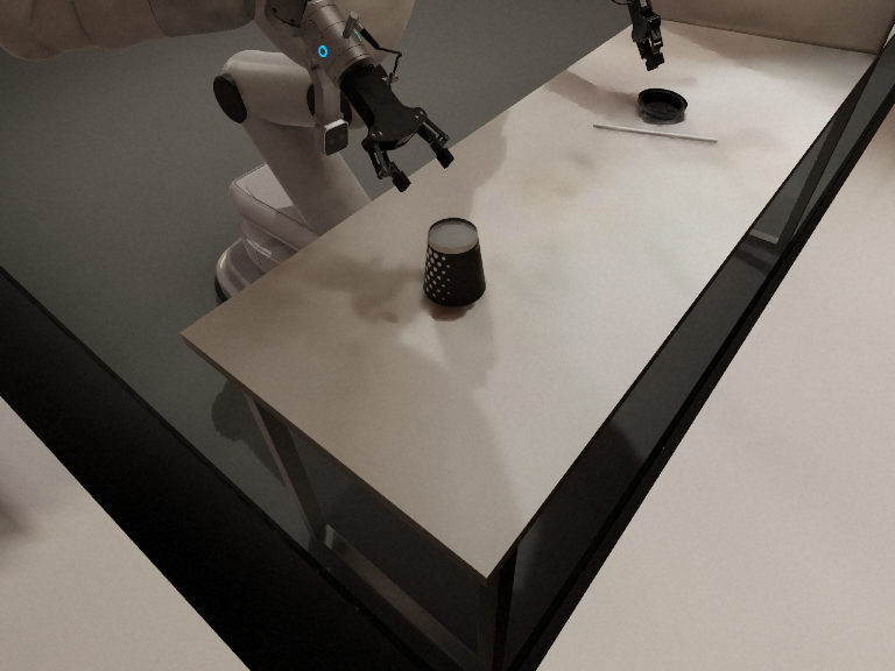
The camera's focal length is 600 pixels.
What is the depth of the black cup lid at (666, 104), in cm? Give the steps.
Real size ≈ 9.0 cm
Endpoints: (640, 104), (687, 104)
Apparent size = 687 − 640 = 47 px
Distance = focal length × real size / apparent size = 600 × 9.0 / 47 = 114.9 cm
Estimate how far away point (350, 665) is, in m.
1.101
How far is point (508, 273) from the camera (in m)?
0.832
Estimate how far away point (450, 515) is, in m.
0.592
